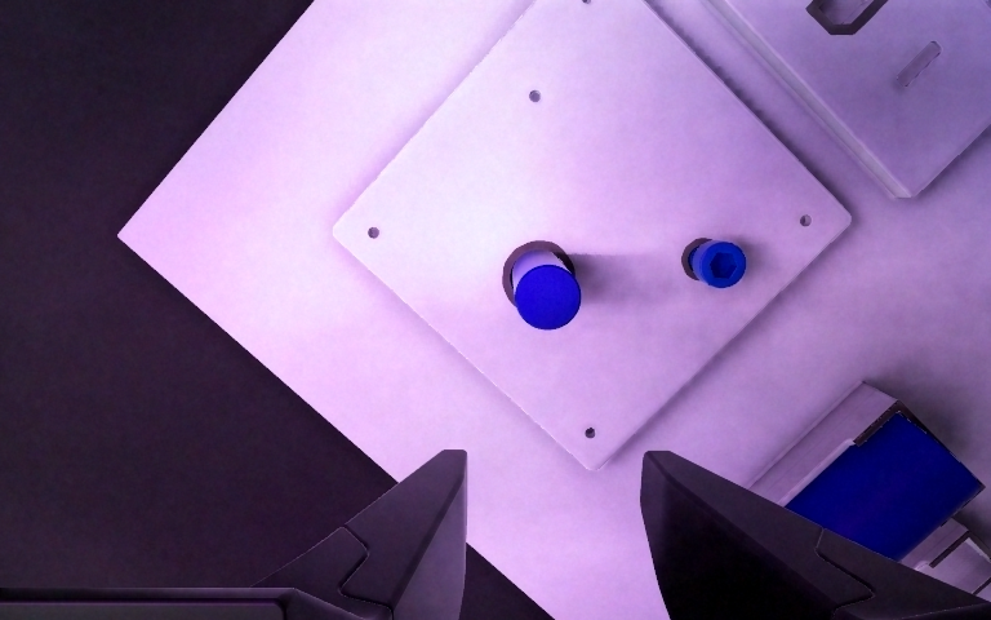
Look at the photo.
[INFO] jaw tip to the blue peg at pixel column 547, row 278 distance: 6.1 centimeters
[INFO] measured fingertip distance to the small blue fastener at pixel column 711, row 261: 9.9 centimeters
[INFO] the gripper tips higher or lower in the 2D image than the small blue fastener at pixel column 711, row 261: lower
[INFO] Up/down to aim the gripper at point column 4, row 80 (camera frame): up
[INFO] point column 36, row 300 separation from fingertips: 19.4 centimeters
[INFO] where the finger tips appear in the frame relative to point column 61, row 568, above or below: above
